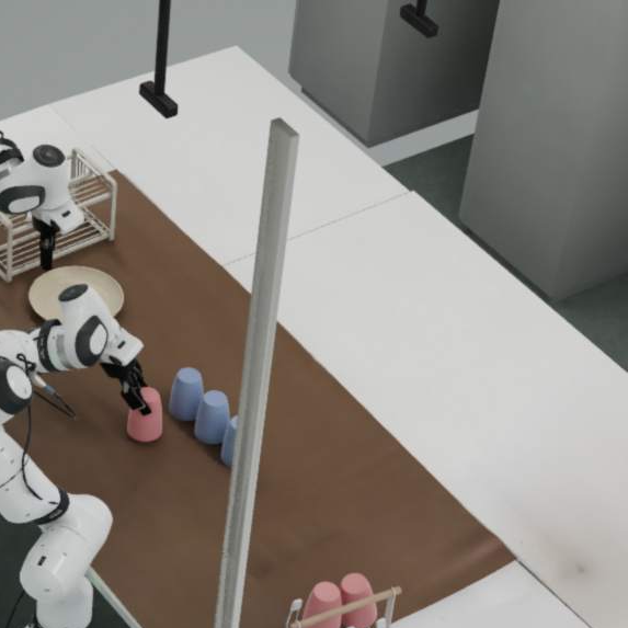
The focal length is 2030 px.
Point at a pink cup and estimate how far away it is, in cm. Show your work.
Position in the image: (135, 425)
Endpoints: (129, 414), (162, 414)
Span in the image = 162 - 129 = 33 px
True span ~ 7.2 cm
Distance = focal length * true span / span in the image = 2030 * 7.2 / 33 = 442.9 cm
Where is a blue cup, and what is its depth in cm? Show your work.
Position in the image: (219, 420)
Endpoints: (208, 443), (218, 391)
Span in the image = sqrt((218 - 208)**2 + (443 - 391)**2) = 53 px
True span ~ 12.1 cm
Distance = focal length * true span / span in the image = 2030 * 12.1 / 53 = 463.5 cm
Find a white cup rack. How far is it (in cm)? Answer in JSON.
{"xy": [381, 625], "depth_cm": 399.1}
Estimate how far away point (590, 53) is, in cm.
566.3
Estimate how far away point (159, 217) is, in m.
5.137
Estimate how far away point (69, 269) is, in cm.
491.2
